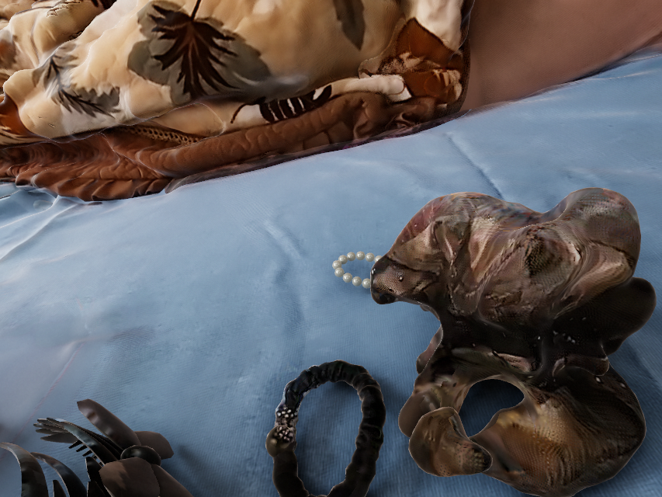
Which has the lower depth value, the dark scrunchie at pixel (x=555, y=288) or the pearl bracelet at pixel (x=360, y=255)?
The dark scrunchie.

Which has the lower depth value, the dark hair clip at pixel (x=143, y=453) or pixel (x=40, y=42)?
The dark hair clip at pixel (x=143, y=453).

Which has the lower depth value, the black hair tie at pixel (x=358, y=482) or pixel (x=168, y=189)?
The black hair tie at pixel (x=358, y=482).

